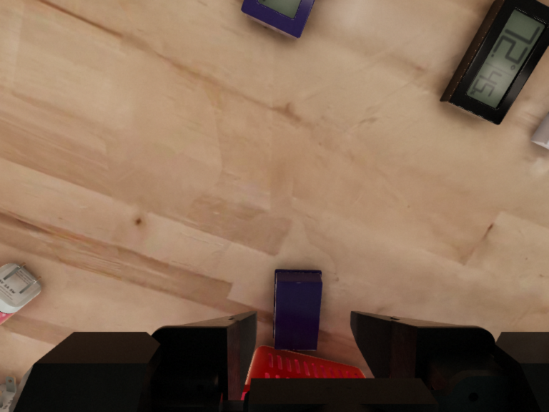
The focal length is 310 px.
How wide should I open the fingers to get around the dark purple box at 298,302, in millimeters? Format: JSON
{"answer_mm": 31}
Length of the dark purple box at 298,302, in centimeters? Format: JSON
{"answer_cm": 5.8}
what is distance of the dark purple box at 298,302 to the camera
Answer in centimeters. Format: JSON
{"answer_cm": 20.9}
